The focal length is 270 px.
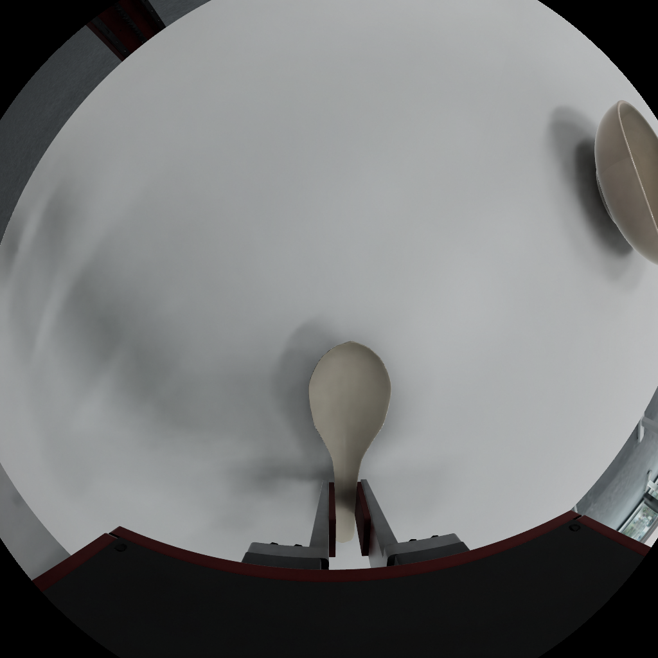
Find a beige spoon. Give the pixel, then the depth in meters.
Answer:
(350, 393), 0.124 meters

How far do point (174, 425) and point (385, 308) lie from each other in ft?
0.520

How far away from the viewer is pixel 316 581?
47 mm

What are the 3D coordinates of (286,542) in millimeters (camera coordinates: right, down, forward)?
(-34, 175, 169)

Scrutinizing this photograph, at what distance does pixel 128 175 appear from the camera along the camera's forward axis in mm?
134

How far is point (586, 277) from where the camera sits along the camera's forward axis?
142 millimetres

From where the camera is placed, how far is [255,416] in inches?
6.07

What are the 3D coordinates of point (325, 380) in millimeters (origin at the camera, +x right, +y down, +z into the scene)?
(-2, 23, 119)

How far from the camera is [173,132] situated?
0.429 ft

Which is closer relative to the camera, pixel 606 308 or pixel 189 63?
pixel 189 63

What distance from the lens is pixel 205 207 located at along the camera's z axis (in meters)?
0.139

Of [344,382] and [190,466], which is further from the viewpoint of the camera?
[190,466]

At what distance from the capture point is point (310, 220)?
140 mm

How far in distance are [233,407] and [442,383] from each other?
0.129 metres

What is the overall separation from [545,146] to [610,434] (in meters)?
0.299

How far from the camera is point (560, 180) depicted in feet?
0.434

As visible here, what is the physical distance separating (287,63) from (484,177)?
0.525 feet
